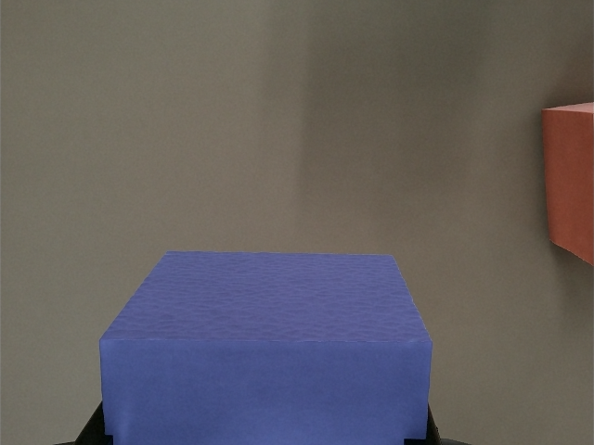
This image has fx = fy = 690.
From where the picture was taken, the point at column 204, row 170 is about 31.9 cm away.
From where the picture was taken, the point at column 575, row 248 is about 29.1 cm away.
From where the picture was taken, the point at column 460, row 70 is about 31.0 cm away.
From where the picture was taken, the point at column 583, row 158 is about 27.0 cm away.
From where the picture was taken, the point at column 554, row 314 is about 33.1 cm away.
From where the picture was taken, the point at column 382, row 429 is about 12.6 cm away.
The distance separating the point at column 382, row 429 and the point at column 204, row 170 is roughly 21.1 cm.
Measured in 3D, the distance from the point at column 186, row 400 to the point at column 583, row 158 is 20.4 cm.
